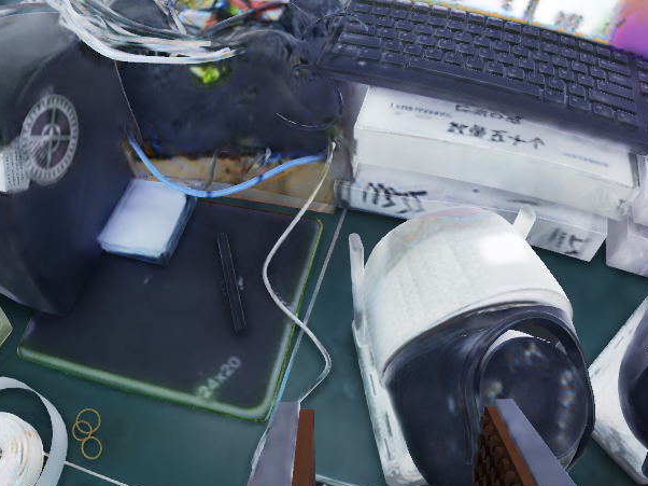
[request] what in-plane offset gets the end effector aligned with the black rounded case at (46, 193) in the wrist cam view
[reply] left: 238 millimetres / up: 25 millimetres
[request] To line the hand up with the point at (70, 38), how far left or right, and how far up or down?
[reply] left: 215 millimetres / up: 146 millimetres
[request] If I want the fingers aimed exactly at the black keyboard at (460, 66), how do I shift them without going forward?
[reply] right: 99 millimetres / up: 122 millimetres
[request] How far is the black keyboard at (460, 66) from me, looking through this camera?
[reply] 438 millimetres
